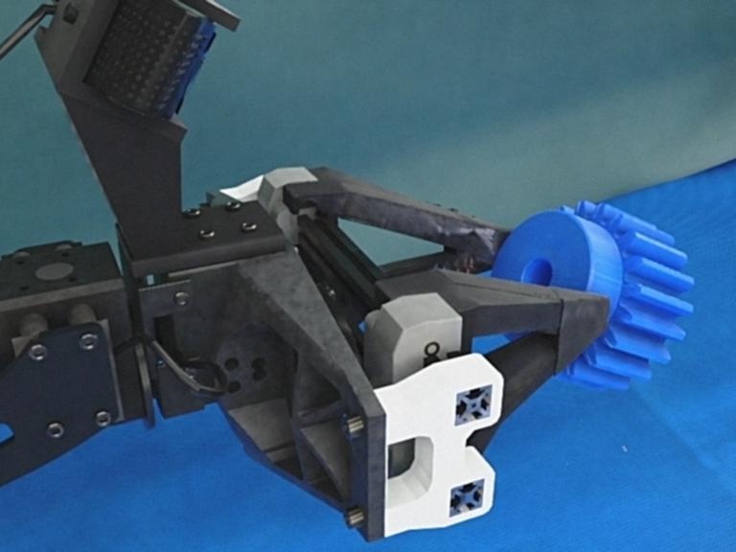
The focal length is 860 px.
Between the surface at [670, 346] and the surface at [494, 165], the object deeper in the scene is the surface at [494, 165].
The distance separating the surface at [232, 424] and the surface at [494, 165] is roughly 46.2 centimetres.
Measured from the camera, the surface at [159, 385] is 24.2 centimetres away.
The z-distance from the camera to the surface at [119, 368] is 23.6 centimetres.
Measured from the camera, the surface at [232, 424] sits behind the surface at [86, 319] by 4.0 centimetres.
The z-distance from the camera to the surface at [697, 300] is 56.6 centimetres.
